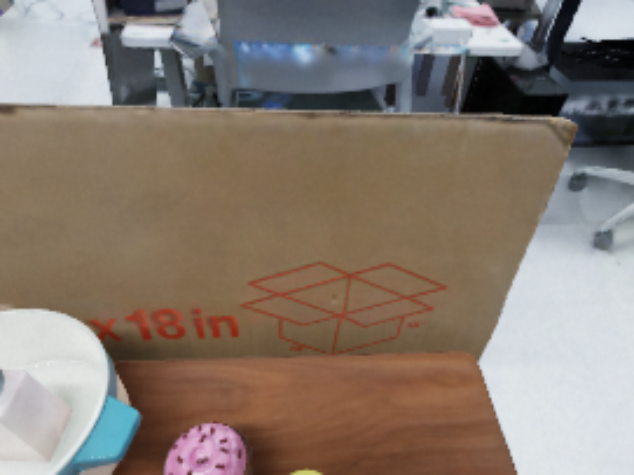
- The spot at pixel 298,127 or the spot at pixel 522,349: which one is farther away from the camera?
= spot at pixel 522,349
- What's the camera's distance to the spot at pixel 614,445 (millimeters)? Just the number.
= 982
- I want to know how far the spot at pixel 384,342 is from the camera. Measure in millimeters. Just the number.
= 348
